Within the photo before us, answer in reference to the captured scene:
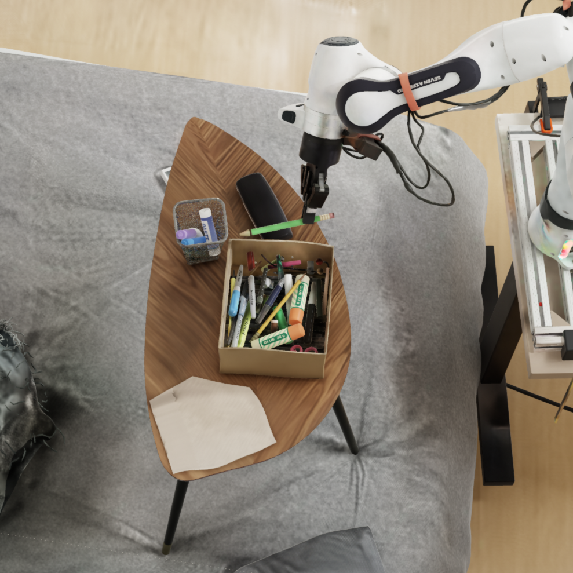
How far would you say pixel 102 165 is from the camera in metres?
4.421

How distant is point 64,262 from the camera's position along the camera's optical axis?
4296 millimetres

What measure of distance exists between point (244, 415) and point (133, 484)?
51.6cm

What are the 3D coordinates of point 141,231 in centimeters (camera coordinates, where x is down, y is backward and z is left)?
(-12.2, -435.7, 32.2)

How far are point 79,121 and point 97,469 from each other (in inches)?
33.42

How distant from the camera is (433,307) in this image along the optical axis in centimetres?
435.9

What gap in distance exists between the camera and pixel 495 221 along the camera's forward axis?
4.946m

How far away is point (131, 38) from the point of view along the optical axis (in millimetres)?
5100

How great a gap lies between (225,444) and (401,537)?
0.625m

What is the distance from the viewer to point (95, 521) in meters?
4.048

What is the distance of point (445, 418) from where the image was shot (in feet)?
13.987

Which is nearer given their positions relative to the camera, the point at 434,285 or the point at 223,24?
the point at 434,285

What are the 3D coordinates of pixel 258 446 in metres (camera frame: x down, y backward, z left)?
(0.298, -3.645, 0.052)

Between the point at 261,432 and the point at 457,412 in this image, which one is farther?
the point at 457,412

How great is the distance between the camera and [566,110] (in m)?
3.761

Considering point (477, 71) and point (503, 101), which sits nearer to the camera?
point (477, 71)

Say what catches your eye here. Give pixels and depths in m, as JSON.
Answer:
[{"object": "wire mesh basket", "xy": [190, 261], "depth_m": 3.809}, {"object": "blue glue stick", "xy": [208, 225], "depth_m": 3.760}, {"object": "flat sheet", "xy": [221, 433], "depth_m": 3.654}, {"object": "black case", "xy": [256, 197], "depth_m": 3.836}]

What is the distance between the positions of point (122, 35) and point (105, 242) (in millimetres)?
953
